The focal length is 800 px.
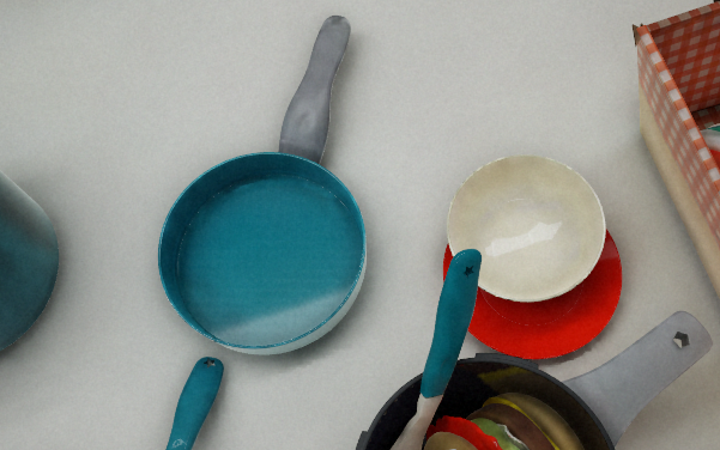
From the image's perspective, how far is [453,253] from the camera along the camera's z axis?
41.2 centimetres

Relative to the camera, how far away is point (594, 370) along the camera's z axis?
0.35 metres

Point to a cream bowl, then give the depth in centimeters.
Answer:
(520, 236), 44.4 centimeters

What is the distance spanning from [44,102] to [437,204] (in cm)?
25.6

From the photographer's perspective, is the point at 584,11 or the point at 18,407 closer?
the point at 18,407

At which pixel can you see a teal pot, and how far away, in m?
[6,309], 0.427 m

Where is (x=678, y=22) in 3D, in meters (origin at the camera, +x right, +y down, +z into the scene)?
(0.154, -0.098, 0.380)

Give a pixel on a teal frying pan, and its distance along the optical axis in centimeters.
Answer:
(228,255), 46.0 centimeters

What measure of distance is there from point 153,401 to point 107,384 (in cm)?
2.9

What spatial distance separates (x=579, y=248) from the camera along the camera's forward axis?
1.403ft

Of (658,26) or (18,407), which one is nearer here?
(658,26)

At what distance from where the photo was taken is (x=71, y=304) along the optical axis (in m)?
0.46

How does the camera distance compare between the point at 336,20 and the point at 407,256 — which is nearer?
the point at 407,256

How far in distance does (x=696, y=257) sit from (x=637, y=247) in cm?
3.3

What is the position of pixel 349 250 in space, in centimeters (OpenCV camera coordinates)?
(-0.6, 1.5, 45.5)

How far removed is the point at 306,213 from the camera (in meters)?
0.47

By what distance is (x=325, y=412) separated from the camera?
429 millimetres

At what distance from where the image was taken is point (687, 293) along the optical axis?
0.43m

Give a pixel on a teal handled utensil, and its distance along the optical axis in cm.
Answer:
[467,266], 31.9 cm

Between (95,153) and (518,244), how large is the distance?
10.31 inches

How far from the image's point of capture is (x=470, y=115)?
481 mm
